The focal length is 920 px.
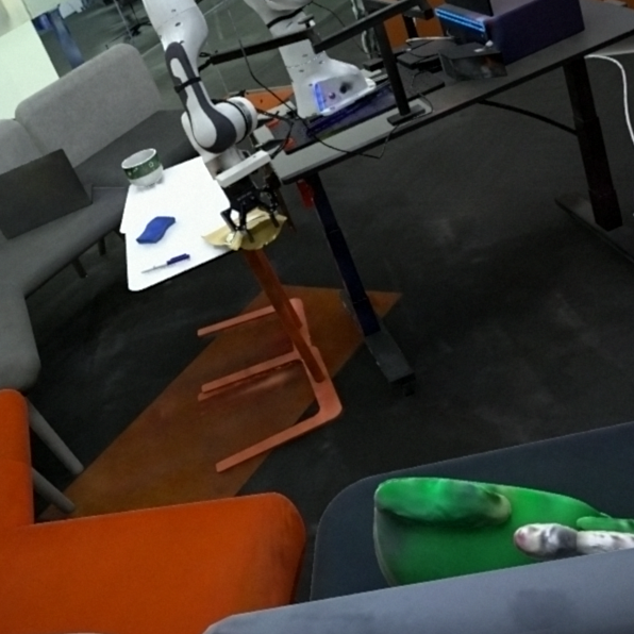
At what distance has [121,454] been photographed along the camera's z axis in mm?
2869

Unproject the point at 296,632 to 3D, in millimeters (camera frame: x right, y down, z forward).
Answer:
(-23, 350, 1022)

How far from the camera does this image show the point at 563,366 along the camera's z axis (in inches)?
98.36

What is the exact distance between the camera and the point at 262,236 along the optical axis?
2280 mm

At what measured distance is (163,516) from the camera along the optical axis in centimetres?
180.8

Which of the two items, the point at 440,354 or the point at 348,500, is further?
the point at 440,354

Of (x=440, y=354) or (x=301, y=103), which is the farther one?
(x=440, y=354)

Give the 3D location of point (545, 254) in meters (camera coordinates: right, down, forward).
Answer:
(0.735, -0.201, 2.982)

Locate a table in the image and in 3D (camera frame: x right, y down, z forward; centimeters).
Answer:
(188, 238), at (-34.5, -21.0, 245.0)

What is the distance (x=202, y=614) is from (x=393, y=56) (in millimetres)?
1375

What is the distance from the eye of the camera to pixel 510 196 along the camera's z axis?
3.39 m

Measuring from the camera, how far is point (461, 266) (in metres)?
3.10

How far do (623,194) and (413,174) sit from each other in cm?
96.3

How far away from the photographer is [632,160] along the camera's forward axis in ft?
10.81

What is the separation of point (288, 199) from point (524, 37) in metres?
1.85

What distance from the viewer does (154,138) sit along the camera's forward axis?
3954 mm

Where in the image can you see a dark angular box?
(466, 60)

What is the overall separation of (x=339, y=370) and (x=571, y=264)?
796 millimetres

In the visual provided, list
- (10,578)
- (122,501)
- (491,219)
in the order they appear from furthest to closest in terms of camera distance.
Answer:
1. (491,219)
2. (122,501)
3. (10,578)
